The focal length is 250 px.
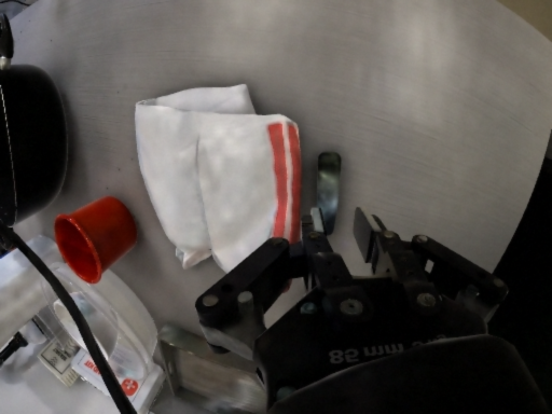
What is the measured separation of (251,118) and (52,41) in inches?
14.75

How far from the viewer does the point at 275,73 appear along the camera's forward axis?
190mm

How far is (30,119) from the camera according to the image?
0.18 m

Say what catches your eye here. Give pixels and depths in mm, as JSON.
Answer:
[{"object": "utensil", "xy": [323, 177], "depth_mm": 199}, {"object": "red mug", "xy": [110, 234], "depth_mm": 236}, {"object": "red striped white towel", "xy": [199, 204], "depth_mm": 228}]

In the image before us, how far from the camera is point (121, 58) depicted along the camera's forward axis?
206mm

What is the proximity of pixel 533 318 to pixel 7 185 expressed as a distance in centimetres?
83.2

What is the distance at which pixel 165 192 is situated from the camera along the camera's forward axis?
0.750ft

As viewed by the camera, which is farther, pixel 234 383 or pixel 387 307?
pixel 234 383

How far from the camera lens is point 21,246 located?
6.9 centimetres

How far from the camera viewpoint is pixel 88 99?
233mm

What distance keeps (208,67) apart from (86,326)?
0.22 m

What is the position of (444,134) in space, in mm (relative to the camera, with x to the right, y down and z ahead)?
(147, -63, 176)

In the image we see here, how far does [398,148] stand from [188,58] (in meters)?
0.21

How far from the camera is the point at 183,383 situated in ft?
1.43

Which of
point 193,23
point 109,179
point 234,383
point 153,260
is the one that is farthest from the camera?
point 234,383

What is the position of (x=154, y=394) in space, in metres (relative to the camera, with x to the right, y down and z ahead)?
(-0.261, 0.402, 0.385)

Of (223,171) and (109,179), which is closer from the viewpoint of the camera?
(223,171)

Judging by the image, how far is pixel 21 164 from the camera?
17.8cm
